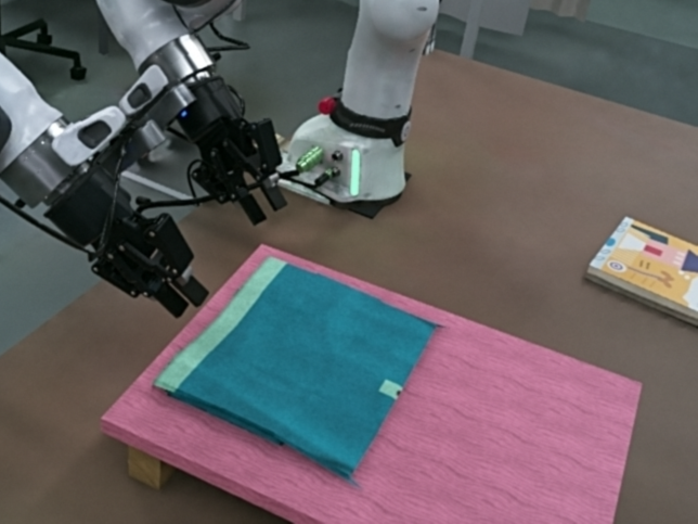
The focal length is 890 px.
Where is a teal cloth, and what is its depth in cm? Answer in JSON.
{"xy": [313, 346], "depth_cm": 101.5}
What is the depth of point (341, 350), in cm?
101.3
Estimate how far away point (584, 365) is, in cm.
104.5
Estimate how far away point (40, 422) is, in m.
1.025
